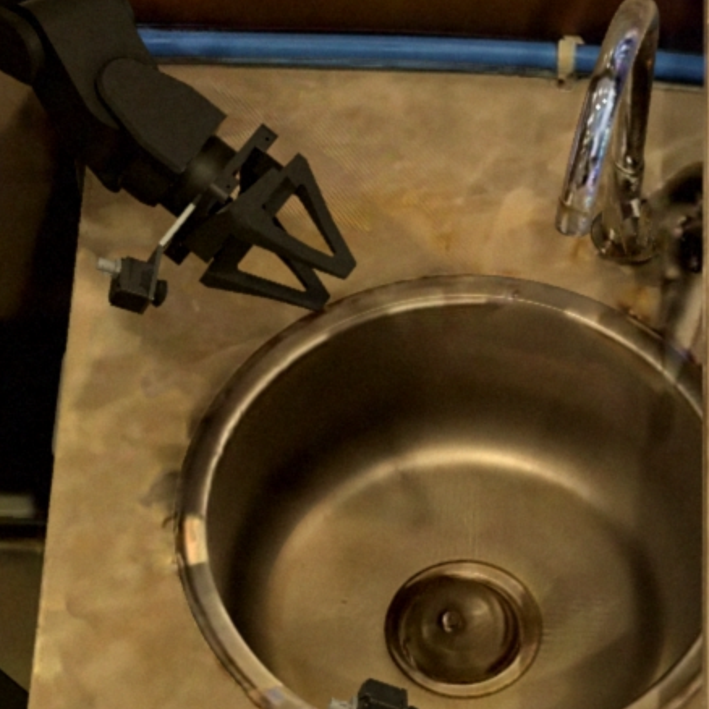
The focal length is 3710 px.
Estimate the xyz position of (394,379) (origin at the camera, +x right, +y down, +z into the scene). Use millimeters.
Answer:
(29, 18, 2685)

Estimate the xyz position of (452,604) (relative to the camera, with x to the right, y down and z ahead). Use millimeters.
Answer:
(70, 180, 2659)

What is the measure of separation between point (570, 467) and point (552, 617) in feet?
0.393

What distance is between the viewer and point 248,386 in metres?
2.584

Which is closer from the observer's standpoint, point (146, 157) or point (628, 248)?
point (146, 157)

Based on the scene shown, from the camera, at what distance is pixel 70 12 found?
91.86 inches

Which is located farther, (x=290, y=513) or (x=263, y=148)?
(x=290, y=513)

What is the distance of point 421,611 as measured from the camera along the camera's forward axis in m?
2.662

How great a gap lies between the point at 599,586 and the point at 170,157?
1.794 ft

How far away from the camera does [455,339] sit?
8.718 ft

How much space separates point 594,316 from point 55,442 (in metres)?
0.404

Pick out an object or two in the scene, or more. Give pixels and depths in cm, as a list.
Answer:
- chrome tap spout (622, 63): 231.8 cm
- blue water pipe (298, 47): 271.8 cm
- sink drain strainer (444, 619): 264.3 cm

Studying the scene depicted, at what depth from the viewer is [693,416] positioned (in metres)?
2.570

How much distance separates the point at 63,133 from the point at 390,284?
1.173ft

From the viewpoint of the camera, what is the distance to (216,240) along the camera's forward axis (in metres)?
2.328

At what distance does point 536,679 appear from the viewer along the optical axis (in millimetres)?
2631

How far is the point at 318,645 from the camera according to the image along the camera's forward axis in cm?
264.6
